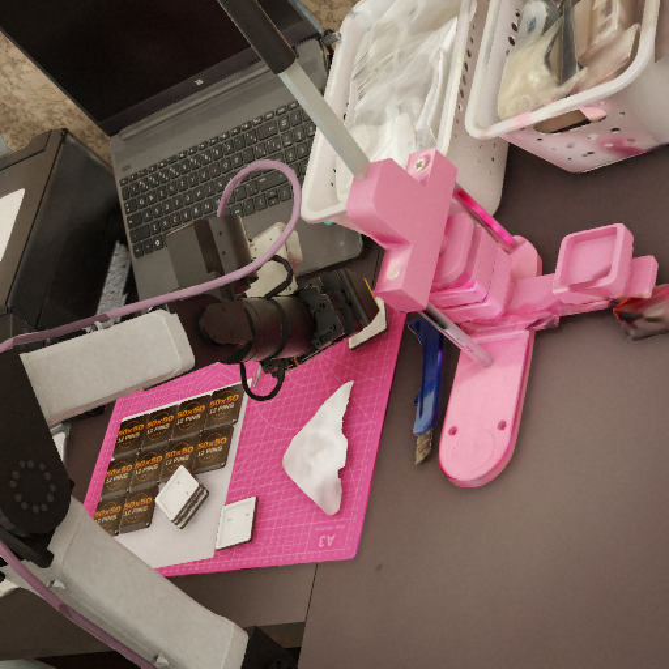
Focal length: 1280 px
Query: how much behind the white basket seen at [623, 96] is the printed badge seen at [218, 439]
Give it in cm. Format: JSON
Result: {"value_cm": 29}
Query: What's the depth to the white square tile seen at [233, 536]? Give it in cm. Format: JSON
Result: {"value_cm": 128}
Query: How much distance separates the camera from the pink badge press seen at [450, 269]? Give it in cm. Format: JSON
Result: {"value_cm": 110}
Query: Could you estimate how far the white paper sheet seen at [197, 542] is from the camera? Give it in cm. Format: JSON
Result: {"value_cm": 132}
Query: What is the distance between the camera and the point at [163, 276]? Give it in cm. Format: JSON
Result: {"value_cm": 157}
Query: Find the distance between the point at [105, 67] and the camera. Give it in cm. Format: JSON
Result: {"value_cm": 153}
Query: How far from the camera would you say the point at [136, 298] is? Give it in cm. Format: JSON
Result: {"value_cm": 166}
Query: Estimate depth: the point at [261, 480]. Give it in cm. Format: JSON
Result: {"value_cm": 130}
